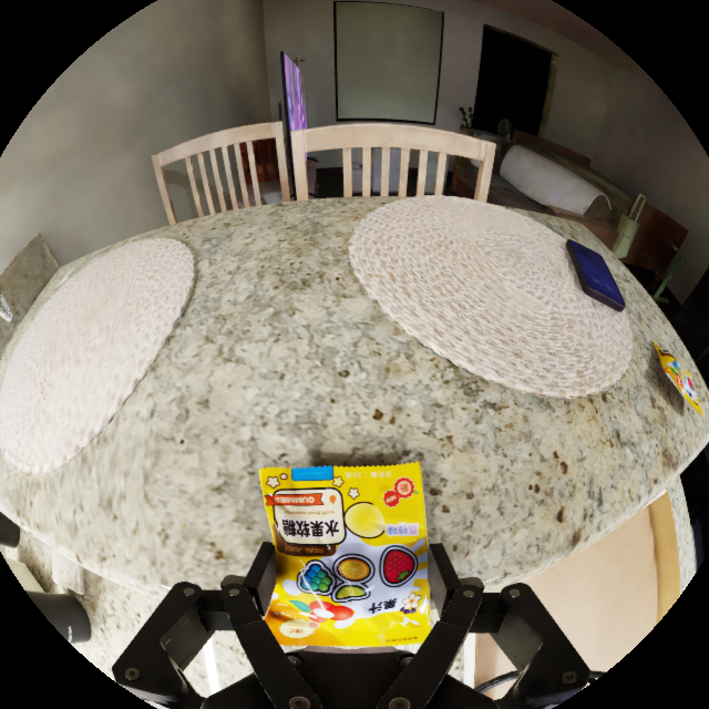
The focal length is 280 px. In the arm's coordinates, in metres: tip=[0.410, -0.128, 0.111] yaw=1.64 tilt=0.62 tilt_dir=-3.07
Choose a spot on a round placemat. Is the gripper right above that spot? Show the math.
Round placemat: at (60, 357)
Spot straight below the gripper: (352, 547)
Offset right in the picture ≈ -0.349 m
Offset up in the picture ≈ 0.127 m
Picture right, in the arm's axes = (cos(yaw), sin(yaw)) = (cos(1.64), sin(1.64)) = (-0.069, 0.998)
Picture up, in the arm's axes = (-sin(yaw), cos(yaw)) = (-0.998, -0.069)
Move = offset right * picture right + offset up * picture up = -0.349 * (-0.069, 0.998) + 0.127 * (-0.998, -0.069) = (-0.103, -0.357) m
Goal = tip + move = (0.410, -0.128) + (-0.103, -0.357) = (0.307, -0.485) m
Distance to move = sqrt((-0.103)^2 + (-0.357)^2) = 0.372 m
Lined up (within 0.02 m)? 0.372 >= 0.02, so no
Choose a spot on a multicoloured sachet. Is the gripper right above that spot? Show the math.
Multicoloured sachet: at (666, 359)
Spot straight below the gripper: (352, 547)
Offset right in the picture ≈ 0.371 m
Offset up in the picture ≈ 0.113 m
Picture right, in the arm's axes = (cos(yaw), sin(yaw)) = (cos(1.64), sin(1.64)) = (-0.069, 0.998)
Picture up, in the arm's axes = (-sin(yaw), cos(yaw)) = (-0.998, -0.069)
Move = offset right * picture right + offset up * picture up = 0.371 * (-0.069, 0.998) + 0.113 * (-0.998, -0.069) = (-0.138, 0.362) m
Goal = tip + move = (0.410, -0.128) + (-0.138, 0.362) = (0.272, 0.234) m
Distance to move = sqrt((-0.138)^2 + 0.362^2) = 0.387 m
Lined up (within 0.02 m)? 0.387 >= 0.02, so no
